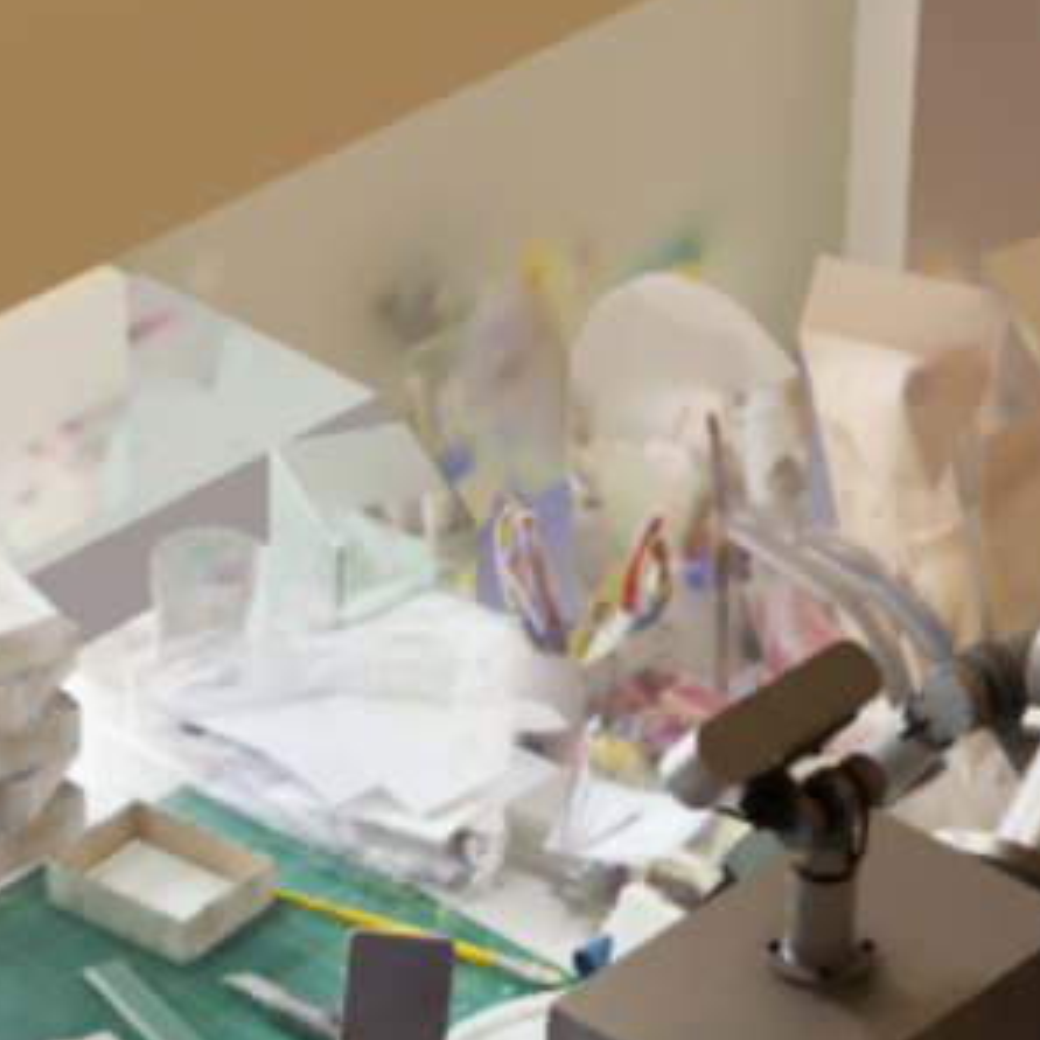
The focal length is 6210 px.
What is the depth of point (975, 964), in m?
3.730
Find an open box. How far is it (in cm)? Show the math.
Pixel: (183, 908)
Opposite edges: (72, 840), (247, 920)
Apparent span = √((247 - 72)² + (920 - 840)²) = 192 px
Actual span ≈ 14.8 cm
Distance = focal length · actual span / apparent span = 6210 · 14.8 / 192 = 478.7 cm
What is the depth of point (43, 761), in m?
4.664
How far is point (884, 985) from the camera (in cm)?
370.8
